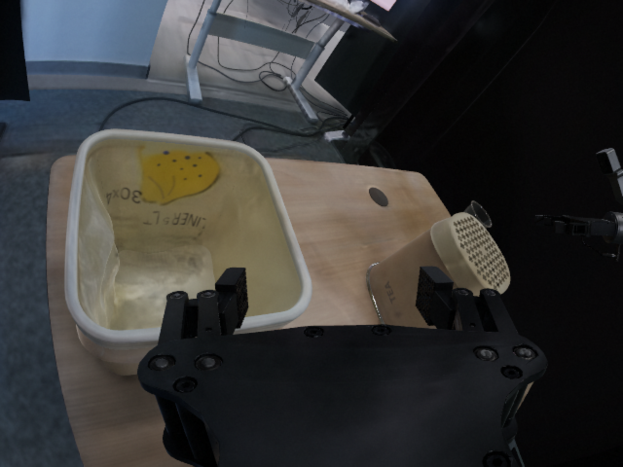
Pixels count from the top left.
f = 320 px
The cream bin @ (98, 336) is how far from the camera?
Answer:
5.0 inches
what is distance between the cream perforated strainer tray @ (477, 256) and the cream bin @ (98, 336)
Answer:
15.2 inches
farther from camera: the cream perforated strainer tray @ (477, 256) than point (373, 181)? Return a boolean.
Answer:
false
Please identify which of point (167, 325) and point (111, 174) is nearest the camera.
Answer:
point (167, 325)
